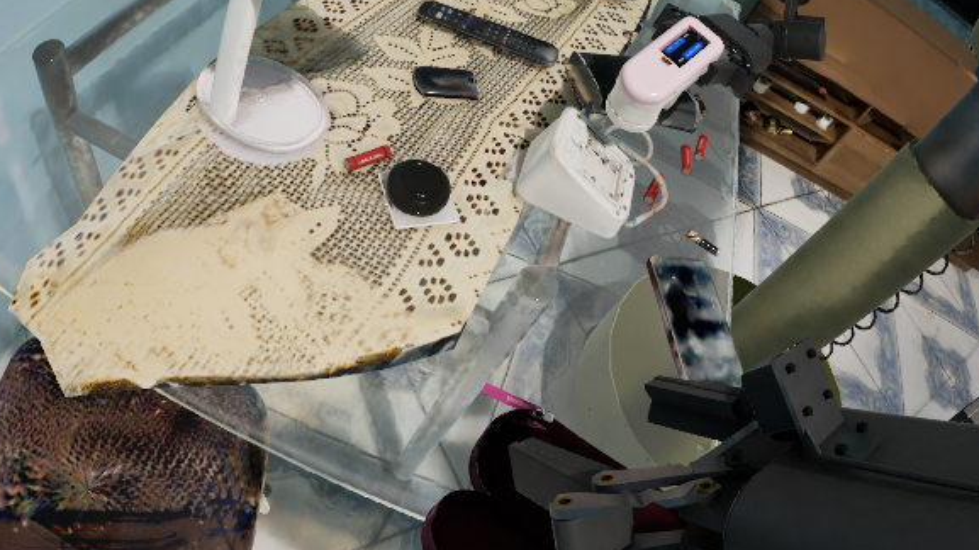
The span of the glossy black round container seen at (408, 189) from edge to edge is 6 centimetres.
The Euclidean distance from the black phone seen at (704, 318) to the glossy black round container seen at (408, 189) measures 33 centimetres.
The physical width of the white blood pressure monitor seen at (577, 180) comes out to 12 centimetres.
The black phone seen at (704, 318) sits 65 centimetres from the camera.
